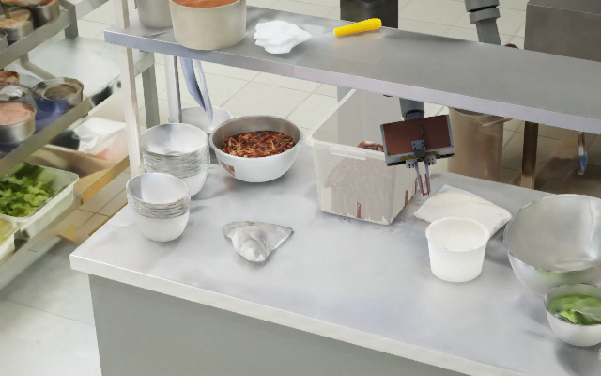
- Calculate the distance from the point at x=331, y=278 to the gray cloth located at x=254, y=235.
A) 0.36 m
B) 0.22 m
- B
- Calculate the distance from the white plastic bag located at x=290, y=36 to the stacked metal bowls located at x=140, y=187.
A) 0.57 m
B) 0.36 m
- A
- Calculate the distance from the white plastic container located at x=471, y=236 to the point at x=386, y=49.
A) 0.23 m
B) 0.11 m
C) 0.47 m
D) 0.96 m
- C
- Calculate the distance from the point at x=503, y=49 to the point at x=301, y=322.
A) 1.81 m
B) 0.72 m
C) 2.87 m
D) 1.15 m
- B
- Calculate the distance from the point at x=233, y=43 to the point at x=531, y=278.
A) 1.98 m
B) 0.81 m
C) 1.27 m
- B
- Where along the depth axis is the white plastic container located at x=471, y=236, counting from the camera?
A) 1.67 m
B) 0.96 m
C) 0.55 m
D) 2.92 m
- D
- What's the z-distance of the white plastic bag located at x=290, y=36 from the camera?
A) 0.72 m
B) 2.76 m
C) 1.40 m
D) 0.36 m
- B
